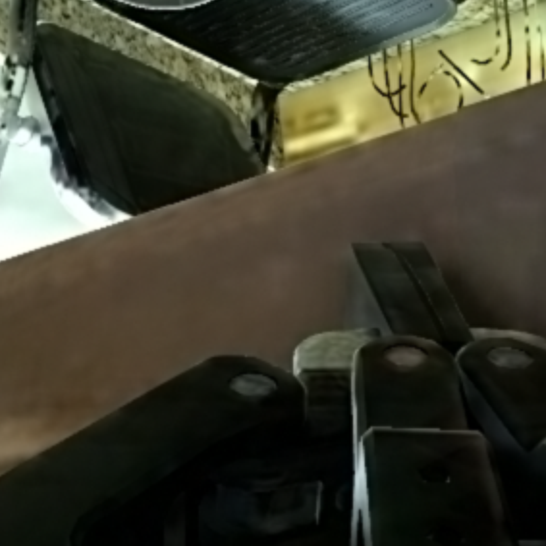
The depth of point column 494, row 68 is 1180 millimetres.
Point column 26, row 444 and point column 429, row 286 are 126 millimetres apart.
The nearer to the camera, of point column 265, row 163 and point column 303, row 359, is point column 303, row 359.
